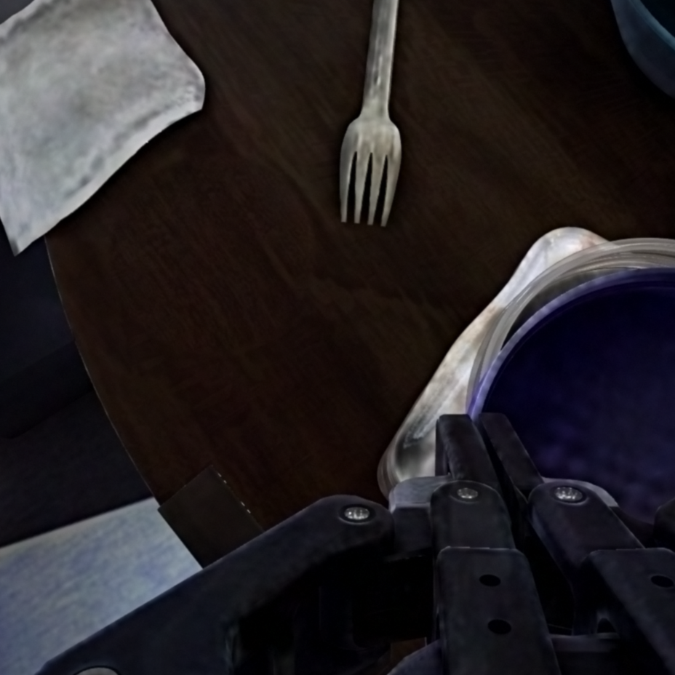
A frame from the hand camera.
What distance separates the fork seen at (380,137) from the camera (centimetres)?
That's 35.3 cm.
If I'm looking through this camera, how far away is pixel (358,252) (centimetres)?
Pixel (358,252) sits about 35.5 cm away.
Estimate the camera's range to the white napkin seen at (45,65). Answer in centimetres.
About 37.0 cm from the camera.
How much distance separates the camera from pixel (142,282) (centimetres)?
The camera is 35.2 cm from pixel (142,282).
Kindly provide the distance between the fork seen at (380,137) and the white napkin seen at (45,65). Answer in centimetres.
That's roughly 16.6 cm.
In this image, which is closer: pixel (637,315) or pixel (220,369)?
Looks like pixel (637,315).
